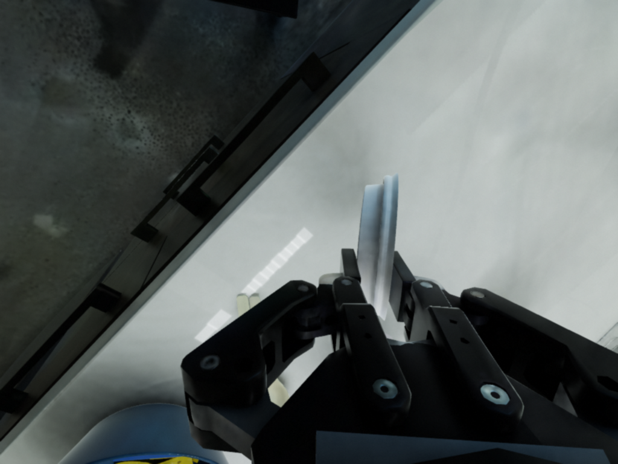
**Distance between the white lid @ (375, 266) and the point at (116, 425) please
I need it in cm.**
26.5 cm.

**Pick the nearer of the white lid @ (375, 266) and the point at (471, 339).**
The point at (471, 339).

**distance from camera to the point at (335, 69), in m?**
0.320 m.

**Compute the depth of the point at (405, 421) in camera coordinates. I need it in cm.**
6.8 cm.

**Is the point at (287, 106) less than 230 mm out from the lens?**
No.

